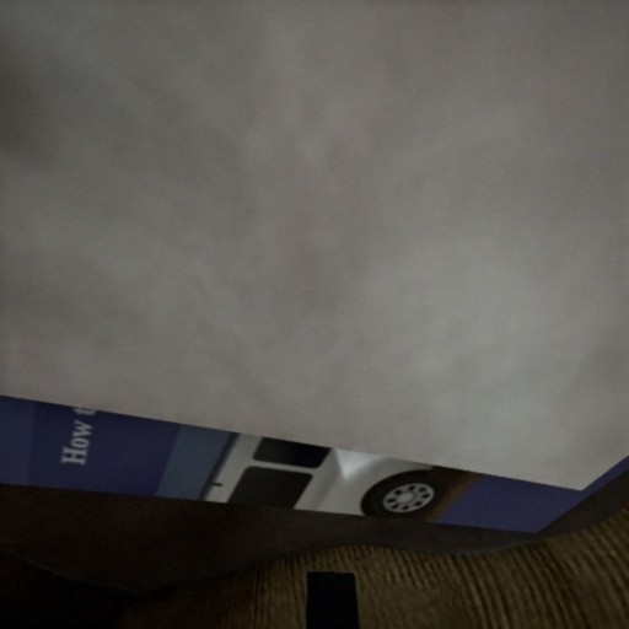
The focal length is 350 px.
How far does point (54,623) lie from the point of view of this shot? Approximately 23.1 centimeters.
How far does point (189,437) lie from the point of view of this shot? Approximately 8.2 centimeters.
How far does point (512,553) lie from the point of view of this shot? Approximately 16.5 centimeters.
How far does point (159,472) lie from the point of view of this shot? Approximately 8.6 centimeters.
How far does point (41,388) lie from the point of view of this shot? Approximately 6.1 centimeters.
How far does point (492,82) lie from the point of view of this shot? Approximately 4.1 centimeters.
